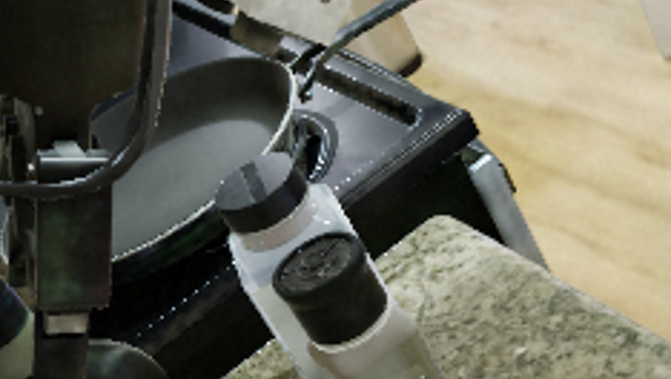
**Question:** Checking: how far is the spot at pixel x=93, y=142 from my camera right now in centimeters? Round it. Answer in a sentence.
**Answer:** Relative to the camera, the spot at pixel x=93, y=142 sits at a depth of 52 cm.

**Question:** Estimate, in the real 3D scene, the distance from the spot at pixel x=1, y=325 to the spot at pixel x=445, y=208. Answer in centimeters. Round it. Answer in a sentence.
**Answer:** The segment joining the spot at pixel x=1, y=325 and the spot at pixel x=445, y=208 has a length of 51 cm.

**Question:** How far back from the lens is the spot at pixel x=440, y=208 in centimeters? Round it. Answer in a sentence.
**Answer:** Measured from the camera, the spot at pixel x=440, y=208 is 99 cm away.

